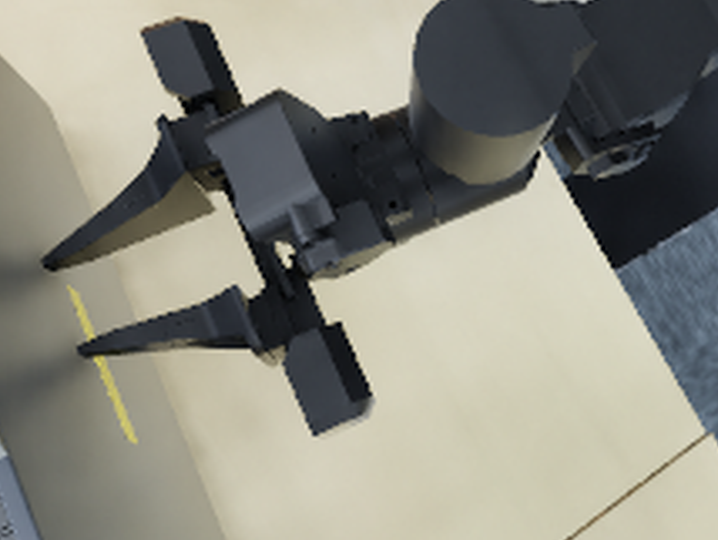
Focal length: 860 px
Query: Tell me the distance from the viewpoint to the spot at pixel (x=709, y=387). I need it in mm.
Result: approx. 1499 mm
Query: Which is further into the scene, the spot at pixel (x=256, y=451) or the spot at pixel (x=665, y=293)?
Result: the spot at pixel (x=665, y=293)
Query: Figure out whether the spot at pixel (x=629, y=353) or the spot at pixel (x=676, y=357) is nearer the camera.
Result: the spot at pixel (x=629, y=353)
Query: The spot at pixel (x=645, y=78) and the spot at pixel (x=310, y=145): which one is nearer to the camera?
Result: the spot at pixel (x=310, y=145)
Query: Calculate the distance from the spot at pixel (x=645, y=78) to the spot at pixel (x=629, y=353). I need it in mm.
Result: approx. 298 mm
